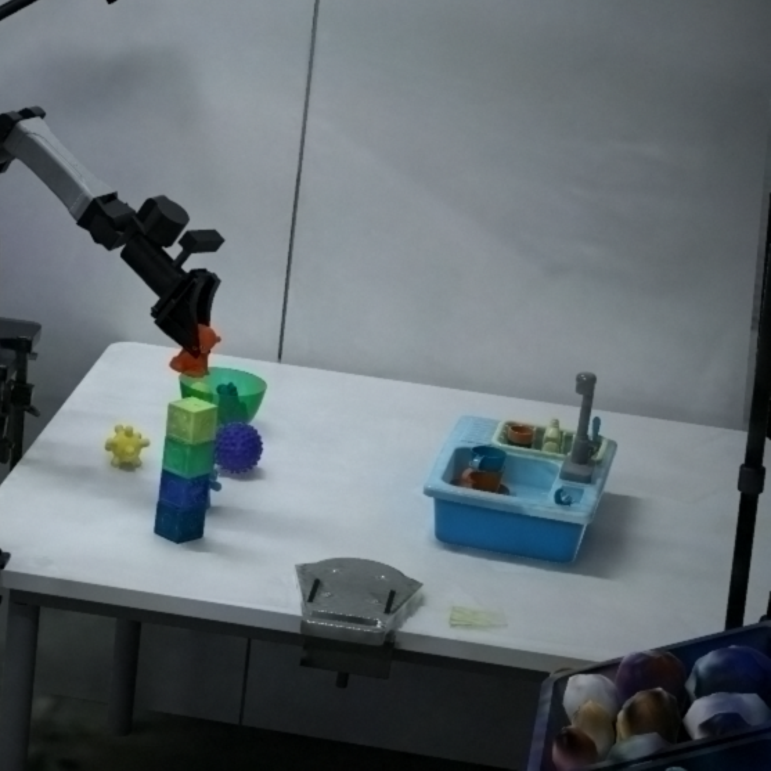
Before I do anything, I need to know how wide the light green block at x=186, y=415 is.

0.08 m

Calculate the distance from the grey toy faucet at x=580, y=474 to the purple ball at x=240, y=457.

0.55 m

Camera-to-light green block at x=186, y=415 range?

4.18 m

